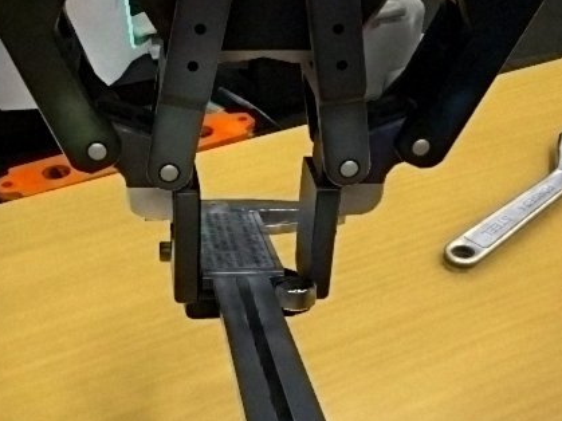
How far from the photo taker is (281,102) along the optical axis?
0.678 meters

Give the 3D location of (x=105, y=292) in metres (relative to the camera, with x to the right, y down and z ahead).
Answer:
(-0.078, 0.037, 0.354)

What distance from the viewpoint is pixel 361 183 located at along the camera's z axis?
0.720ft

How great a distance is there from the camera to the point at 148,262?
37.3cm

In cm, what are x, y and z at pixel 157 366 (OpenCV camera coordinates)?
(-4.9, 6.3, 32.0)

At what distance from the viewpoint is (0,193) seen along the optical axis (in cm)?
52.4

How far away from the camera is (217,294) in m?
0.220

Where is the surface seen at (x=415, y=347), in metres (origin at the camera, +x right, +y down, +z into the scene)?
(0.054, 0.056, 0.334)

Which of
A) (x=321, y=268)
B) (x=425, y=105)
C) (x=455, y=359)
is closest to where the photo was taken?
(x=425, y=105)

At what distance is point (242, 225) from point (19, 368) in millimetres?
118

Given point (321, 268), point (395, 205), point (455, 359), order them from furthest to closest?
point (395, 205) → point (455, 359) → point (321, 268)

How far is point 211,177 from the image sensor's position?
1.415ft

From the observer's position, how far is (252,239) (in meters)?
0.259

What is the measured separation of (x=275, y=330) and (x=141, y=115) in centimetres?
6.6

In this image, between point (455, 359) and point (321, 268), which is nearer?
point (321, 268)

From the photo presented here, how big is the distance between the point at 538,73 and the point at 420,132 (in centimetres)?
36.2

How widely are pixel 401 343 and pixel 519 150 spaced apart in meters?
0.173

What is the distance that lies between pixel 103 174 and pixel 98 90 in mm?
338

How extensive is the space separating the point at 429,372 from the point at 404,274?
59 millimetres

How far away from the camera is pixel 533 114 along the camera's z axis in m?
0.494

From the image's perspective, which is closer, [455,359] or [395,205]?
[455,359]

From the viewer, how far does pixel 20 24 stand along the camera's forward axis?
7.09 inches
